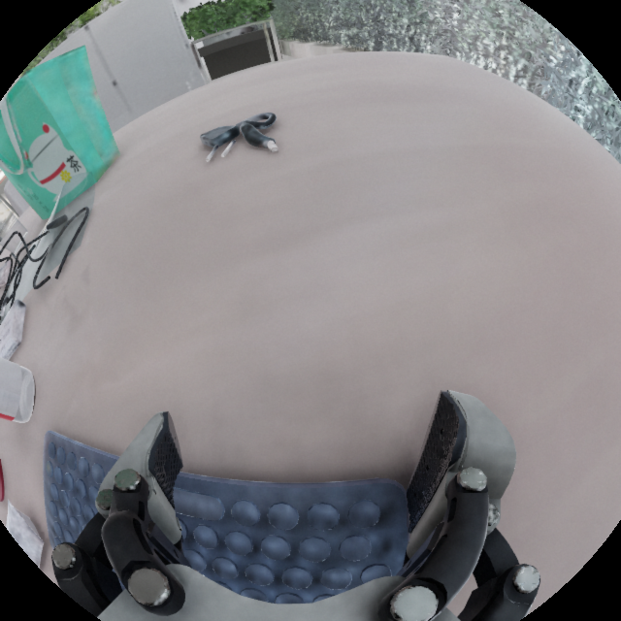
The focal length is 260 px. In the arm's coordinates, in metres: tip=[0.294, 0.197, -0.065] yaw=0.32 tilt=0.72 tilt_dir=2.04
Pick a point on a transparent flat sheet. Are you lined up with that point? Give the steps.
Transparent flat sheet: at (69, 203)
Going straight down, the gripper lands at: (303, 418)
Offset right in the image ≈ -0.359 m
Offset up in the image ≈ 0.248 m
Image right, in the arm's axes = (cos(yaw), sin(yaw)) = (cos(0.32), sin(0.32)) = (0.949, 0.315)
Image up, in the arm's axes = (-sin(yaw), cos(yaw)) = (-0.315, 0.949)
Move = offset right * image right + offset up * image up = -0.359 * (0.949, 0.315) + 0.248 * (-0.315, 0.949) = (-0.419, 0.122) m
New position = tip + move = (0.294, 0.197) + (-0.419, 0.122) = (-0.125, 0.319) m
Distance to move = sqrt((-0.419)^2 + 0.122^2) = 0.436 m
Lined up (within 0.02 m)? 0.436 >= 0.02, so no
